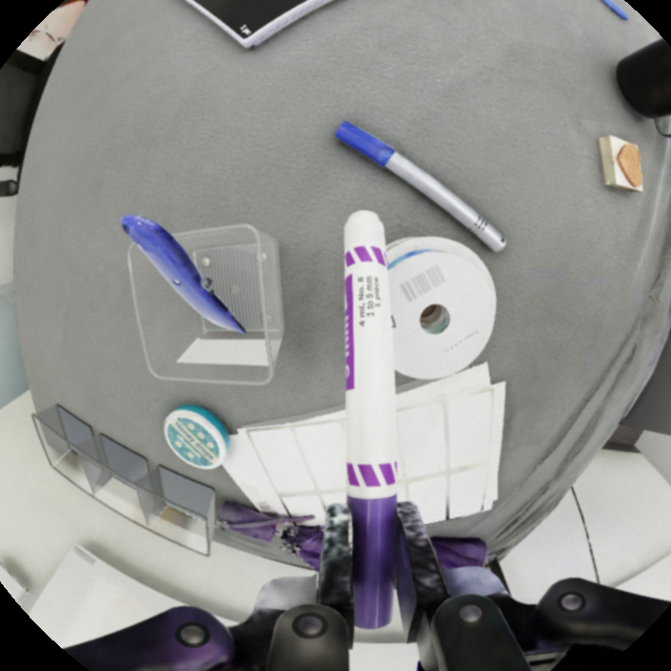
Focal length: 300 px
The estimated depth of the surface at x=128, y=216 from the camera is 128mm.
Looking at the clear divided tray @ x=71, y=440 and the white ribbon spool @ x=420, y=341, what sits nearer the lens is the white ribbon spool.
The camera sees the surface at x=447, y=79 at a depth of 168mm.
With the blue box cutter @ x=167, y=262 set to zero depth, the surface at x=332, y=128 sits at 39mm.
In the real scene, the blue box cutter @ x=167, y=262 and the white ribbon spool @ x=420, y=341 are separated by 164mm, point to point.
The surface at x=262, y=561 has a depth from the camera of 389mm.
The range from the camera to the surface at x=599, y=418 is 259mm.
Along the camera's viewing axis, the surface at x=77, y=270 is 248mm out.
